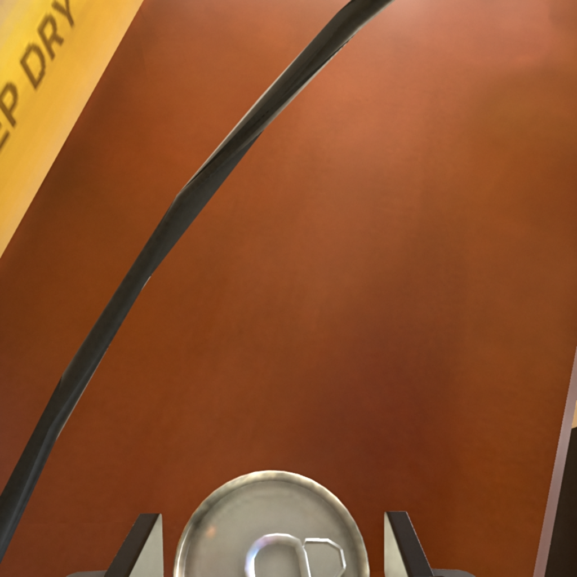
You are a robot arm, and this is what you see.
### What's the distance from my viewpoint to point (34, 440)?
11.8 centimetres.

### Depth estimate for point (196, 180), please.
12.2 centimetres.

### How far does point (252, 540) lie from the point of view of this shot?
16.4 centimetres.

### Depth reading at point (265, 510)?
16.7 centimetres.

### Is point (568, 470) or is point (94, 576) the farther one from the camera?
Point (568, 470).

